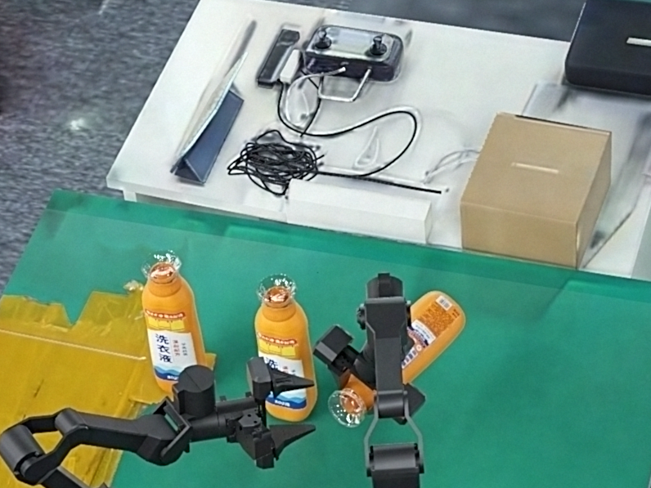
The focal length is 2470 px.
1. Using depth, how far is the tablet located at <209, 145> from the brown cardboard box located at <550, 203>?
0.70 m
2. Using depth, how far is the long white box located at <417, 230> from the point at <629, 21>?
0.65 m
3. Using depth, how far is the orange bottle located at <163, 315> from the black bar located at <271, 69>?
0.85 m
4. Using depth, how far is the remote control located at <331, 40> from the point at <269, 65>?
0.13 m
5. Using depth, how far is the point at <217, 474> from the point at <599, 67>?
1.14 m
6. Using depth, how far is the point at <619, 313> from the point at <214, 113>?
0.84 m
